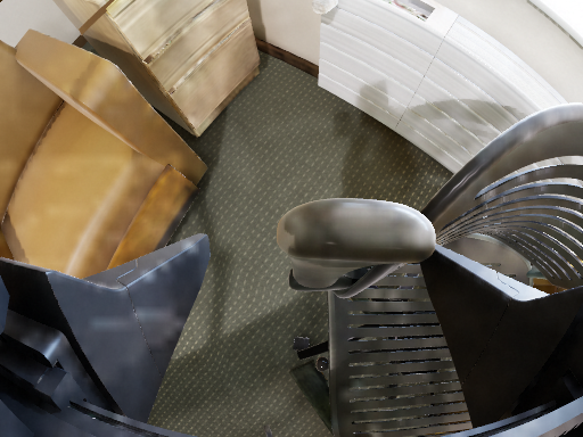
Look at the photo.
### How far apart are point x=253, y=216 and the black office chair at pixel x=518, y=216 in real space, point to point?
86.2cm

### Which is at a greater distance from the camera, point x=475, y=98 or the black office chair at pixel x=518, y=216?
point x=475, y=98

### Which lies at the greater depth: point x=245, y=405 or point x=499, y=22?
point x=245, y=405

